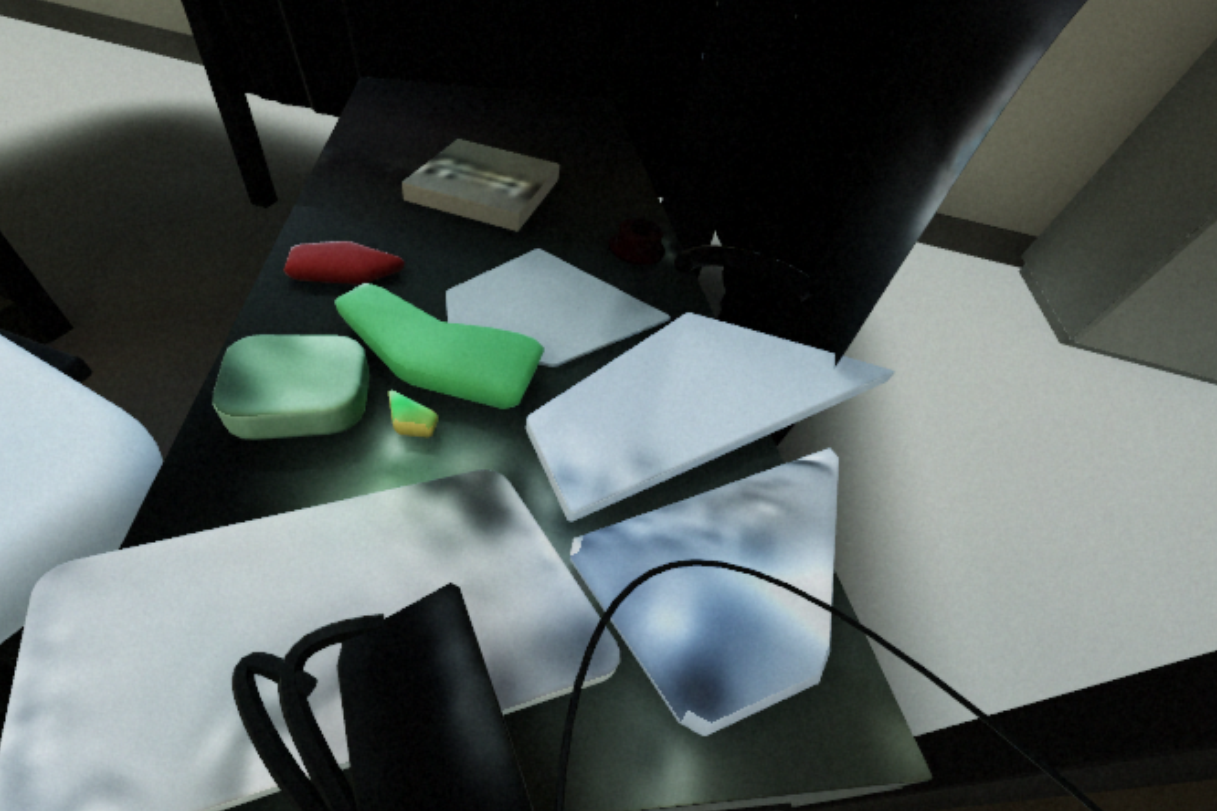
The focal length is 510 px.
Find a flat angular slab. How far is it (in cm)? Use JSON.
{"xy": [698, 663], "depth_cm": 13.7}
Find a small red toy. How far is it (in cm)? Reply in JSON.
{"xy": [342, 269], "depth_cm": 24.8}
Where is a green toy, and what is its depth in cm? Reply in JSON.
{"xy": [501, 380], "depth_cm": 19.9}
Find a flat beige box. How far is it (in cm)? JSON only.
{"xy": [492, 187], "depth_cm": 31.5}
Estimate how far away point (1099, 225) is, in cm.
132.6
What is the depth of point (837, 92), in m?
0.533
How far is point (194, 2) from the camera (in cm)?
106.6
